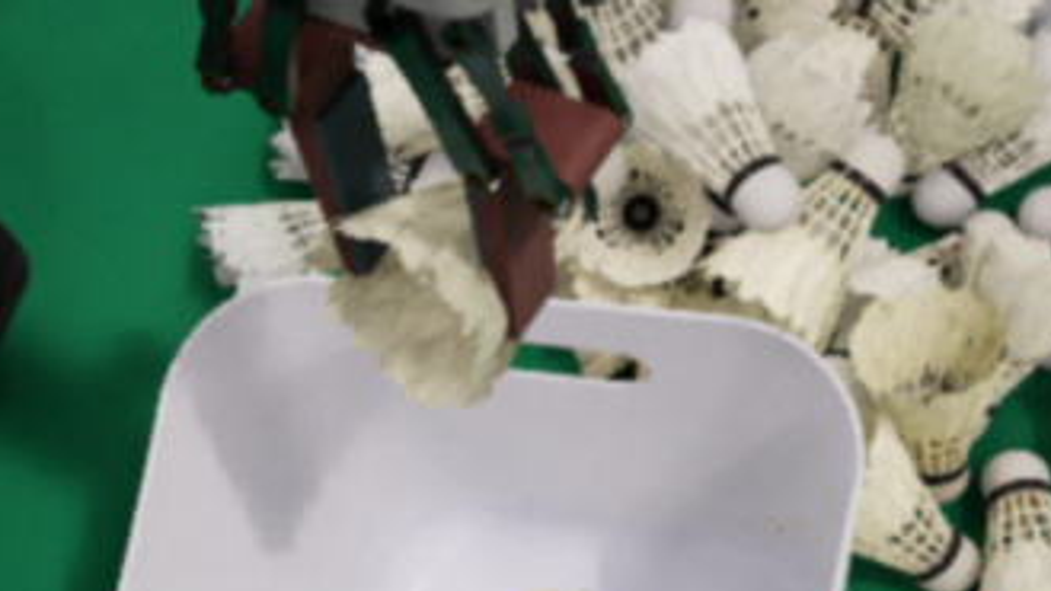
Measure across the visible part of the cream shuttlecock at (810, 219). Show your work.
Actual size ≈ 8.2 cm
Opposite edges: (759, 309), (859, 134)
Size in the image = √((859 - 759)² + (309 - 134)²) = 202 px
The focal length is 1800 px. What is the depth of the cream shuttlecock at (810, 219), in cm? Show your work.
Distance from the camera = focal length × actual size / size in the image = 1800 × 8.2 / 202 = 73.1 cm
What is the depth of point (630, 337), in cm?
60.6
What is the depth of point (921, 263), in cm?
73.3
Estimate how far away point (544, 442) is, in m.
0.698
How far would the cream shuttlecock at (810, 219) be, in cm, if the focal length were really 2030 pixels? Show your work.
Distance from the camera = focal length × actual size / size in the image = 2030 × 8.2 / 202 = 82.4 cm
